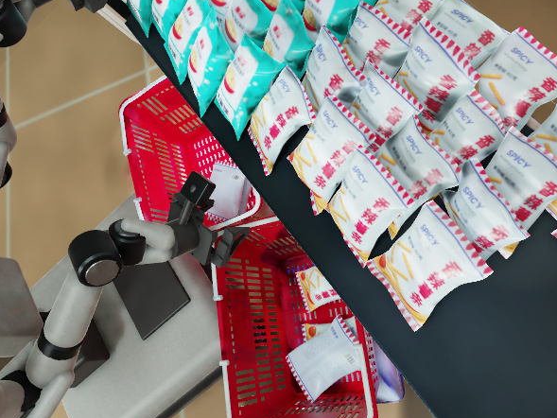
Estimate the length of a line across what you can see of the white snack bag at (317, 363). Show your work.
Physical span ~ 14.7 cm
Endpoints: (296, 379), (355, 337)
Span in pixels = sqrt((355 - 296)**2 + (379 - 337)**2) = 72 px
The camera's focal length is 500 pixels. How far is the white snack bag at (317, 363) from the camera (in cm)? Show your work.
Distance from the camera = focal length * physical span / span in pixels = 500 * 14.7 / 72 = 102.1 cm
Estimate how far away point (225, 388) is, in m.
0.868
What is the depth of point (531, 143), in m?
0.566
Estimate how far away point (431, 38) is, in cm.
63.7
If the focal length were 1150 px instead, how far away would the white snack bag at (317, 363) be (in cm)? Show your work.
Distance from the camera = focal length * physical span / span in pixels = 1150 * 14.7 / 72 = 234.8 cm
